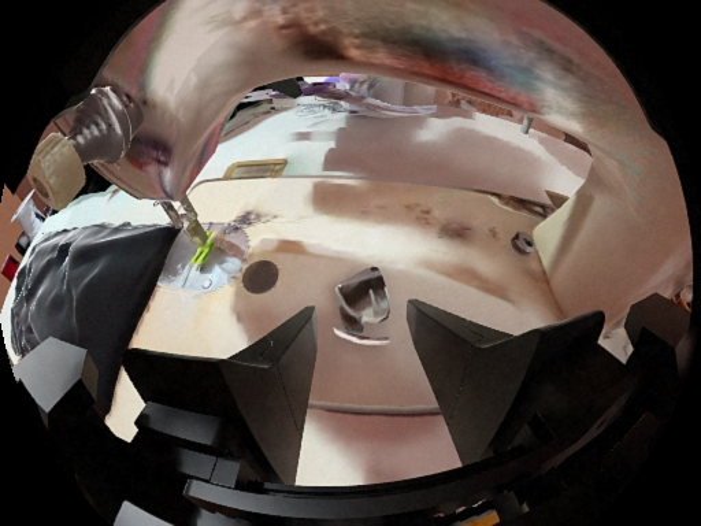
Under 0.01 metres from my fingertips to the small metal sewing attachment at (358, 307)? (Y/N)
N
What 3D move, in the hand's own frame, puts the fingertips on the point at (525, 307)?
Shift 0.116 metres to the right, 0.016 metres down and 0.020 metres forward.
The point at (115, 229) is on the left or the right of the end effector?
Left, that's it.
